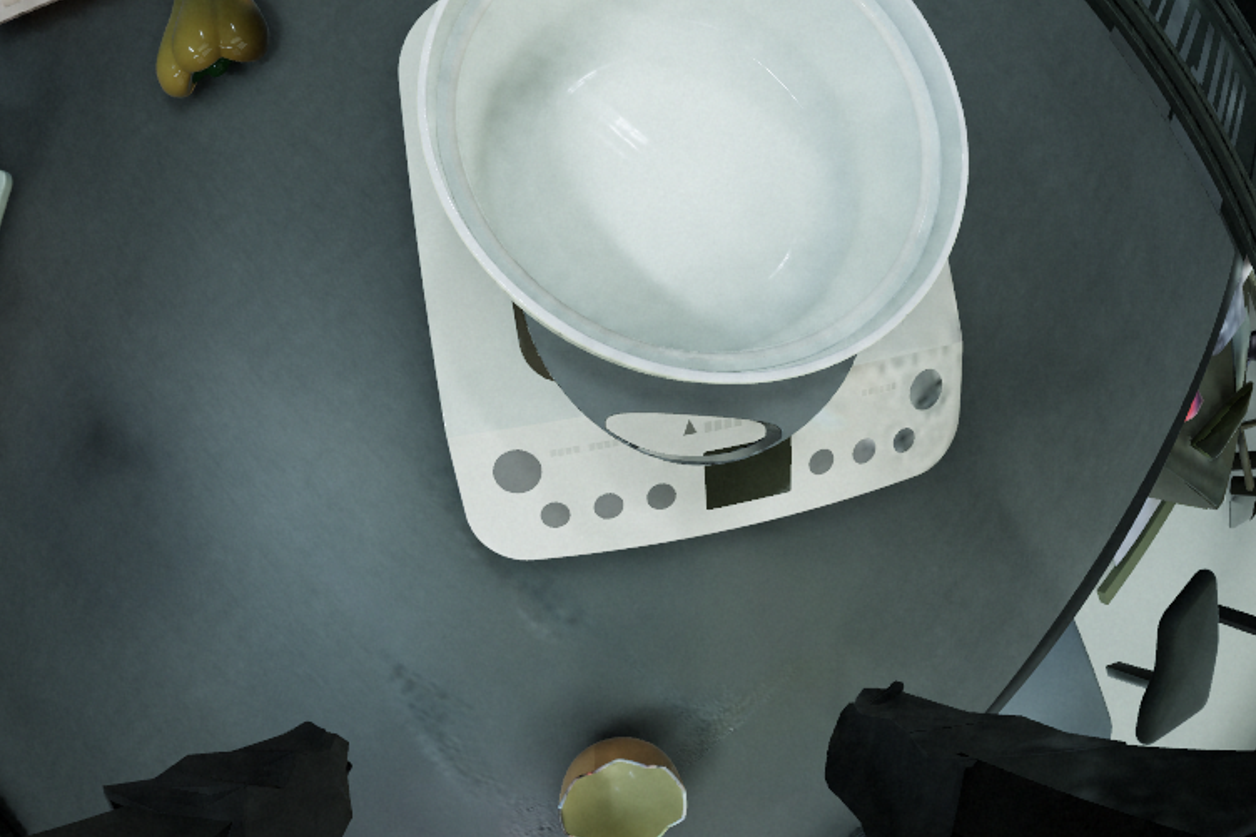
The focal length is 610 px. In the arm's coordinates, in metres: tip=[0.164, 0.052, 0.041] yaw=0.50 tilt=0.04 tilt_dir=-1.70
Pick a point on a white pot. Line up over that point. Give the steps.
White pot: pixel (703, 27)
Going straight down, the gripper lands at: (575, 551)
Offset right in the image ≈ 0.039 m
Offset up in the image ≈ 0.152 m
Image right, in the arm's axes = (cos(yaw), sin(yaw)) = (cos(0.50), sin(0.50)) = (0.878, 0.479)
Image up, in the arm's axes = (-sin(yaw), cos(yaw)) = (-0.479, 0.878)
Move = offset right × image right + offset up × image up = 0.039 × (0.878, 0.479) + 0.152 × (-0.479, 0.878) = (-0.039, 0.152) m
Target = tip + move = (0.164, 0.052) + (-0.039, 0.152) = (0.125, 0.204) m
Length of the move = √((-0.039)² + 0.152²) = 0.157 m
Already lined up (within 0.02 m)? 0.157 ≥ 0.02, so no
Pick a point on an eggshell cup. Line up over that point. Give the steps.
Eggshell cup: pixel (615, 797)
Going straight down, the gripper lands at: (575, 551)
Offset right in the image ≈ 0.018 m
Offset up in the image ≈ -0.105 m
Image right, in the arm's axes = (cos(yaw), sin(yaw)) = (cos(0.50), sin(0.50)) = (0.878, 0.479)
Image up, in the arm's axes = (-sin(yaw), cos(yaw)) = (-0.479, 0.878)
Move = offset right × image right + offset up × image up = 0.018 × (0.878, 0.479) + (-0.105) × (-0.479, 0.878) = (0.066, -0.084) m
Target = tip + move = (0.164, 0.052) + (0.066, -0.084) = (0.230, -0.032) m
Length of the move = √(0.066² + (-0.084)²) = 0.107 m
Already lined up (within 0.02 m)? 0.107 ≥ 0.02, so no
